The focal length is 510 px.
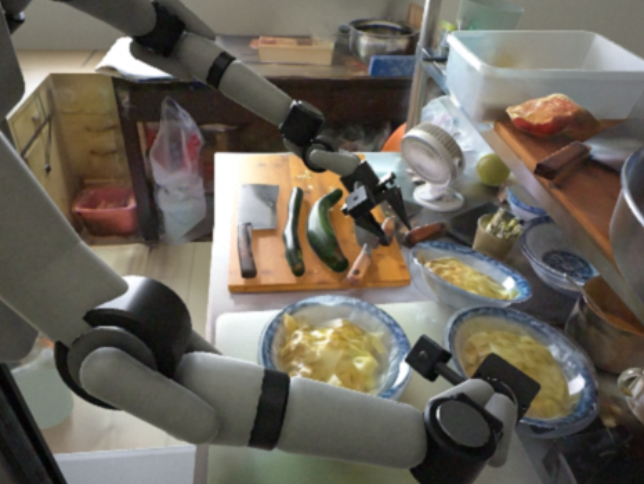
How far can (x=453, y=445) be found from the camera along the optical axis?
1.329ft

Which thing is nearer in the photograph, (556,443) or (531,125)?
(556,443)

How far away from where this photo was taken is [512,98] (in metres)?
0.830

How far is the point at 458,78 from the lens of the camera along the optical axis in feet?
3.026

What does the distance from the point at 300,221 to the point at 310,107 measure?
0.284m

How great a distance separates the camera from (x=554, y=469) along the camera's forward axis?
0.653m

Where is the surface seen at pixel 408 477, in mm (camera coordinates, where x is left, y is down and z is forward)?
(-109, 297, 638)

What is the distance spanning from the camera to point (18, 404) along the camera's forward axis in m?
0.849

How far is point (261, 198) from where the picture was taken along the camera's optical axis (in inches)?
44.44

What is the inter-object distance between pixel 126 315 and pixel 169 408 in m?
0.073

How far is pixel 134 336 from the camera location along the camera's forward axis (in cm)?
35.9

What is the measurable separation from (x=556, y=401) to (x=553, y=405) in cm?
1.0

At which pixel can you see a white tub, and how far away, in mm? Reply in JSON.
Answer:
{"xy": [498, 72], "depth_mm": 793}

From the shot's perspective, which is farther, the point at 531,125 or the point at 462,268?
the point at 462,268

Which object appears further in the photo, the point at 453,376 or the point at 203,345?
the point at 453,376

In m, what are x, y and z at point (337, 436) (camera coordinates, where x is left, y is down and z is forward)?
(-0.012, 0.153, 0.400)

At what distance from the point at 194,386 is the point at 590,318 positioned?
0.663m

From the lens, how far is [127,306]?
0.365 m

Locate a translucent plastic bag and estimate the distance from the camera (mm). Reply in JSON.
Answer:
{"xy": [178, 159], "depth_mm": 1963}

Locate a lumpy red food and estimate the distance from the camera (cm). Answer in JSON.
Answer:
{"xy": [568, 114], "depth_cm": 73.6}
